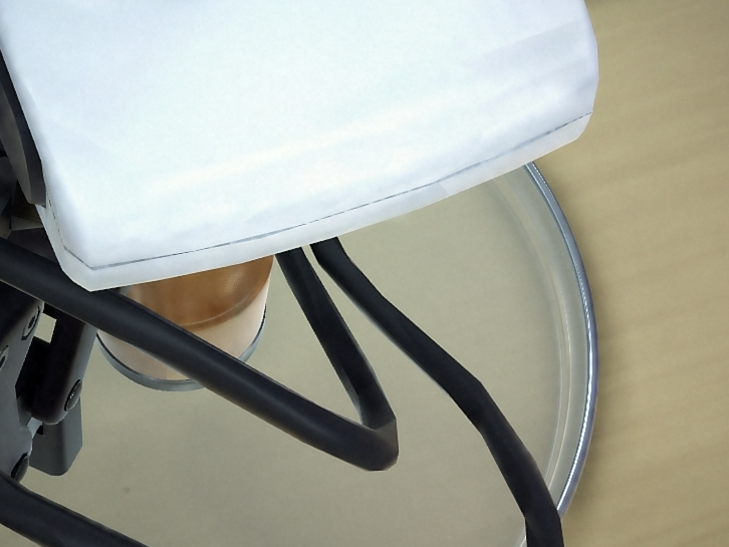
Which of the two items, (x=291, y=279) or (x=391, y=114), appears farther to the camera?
(x=291, y=279)

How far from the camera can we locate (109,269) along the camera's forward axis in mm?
276

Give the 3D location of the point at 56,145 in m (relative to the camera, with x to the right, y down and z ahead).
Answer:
(-0.032, -0.013, 0.269)

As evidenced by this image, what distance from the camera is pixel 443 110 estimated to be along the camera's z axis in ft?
0.91

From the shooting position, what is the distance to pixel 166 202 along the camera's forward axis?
271 mm

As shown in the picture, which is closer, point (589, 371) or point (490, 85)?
point (490, 85)

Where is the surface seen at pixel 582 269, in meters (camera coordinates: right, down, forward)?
(0.045, -0.001, 0.528)

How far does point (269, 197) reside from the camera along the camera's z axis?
0.27 metres

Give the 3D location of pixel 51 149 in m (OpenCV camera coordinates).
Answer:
(-0.033, -0.013, 0.269)

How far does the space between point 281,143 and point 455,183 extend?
0.91 inches

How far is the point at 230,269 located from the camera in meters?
0.47

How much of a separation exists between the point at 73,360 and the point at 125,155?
14.8 cm

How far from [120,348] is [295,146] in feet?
0.71

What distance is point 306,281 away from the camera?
1.254 ft

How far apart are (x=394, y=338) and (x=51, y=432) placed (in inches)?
3.54

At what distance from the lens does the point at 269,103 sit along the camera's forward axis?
10.76 inches

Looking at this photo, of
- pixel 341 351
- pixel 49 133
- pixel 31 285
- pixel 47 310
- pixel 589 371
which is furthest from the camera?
pixel 589 371

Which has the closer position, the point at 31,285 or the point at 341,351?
the point at 31,285

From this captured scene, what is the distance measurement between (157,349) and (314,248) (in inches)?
2.89

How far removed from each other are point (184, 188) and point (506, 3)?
0.135ft

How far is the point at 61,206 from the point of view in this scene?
27.1 cm

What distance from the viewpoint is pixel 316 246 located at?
39.0 centimetres

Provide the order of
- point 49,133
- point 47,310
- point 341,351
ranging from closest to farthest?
point 49,133
point 341,351
point 47,310
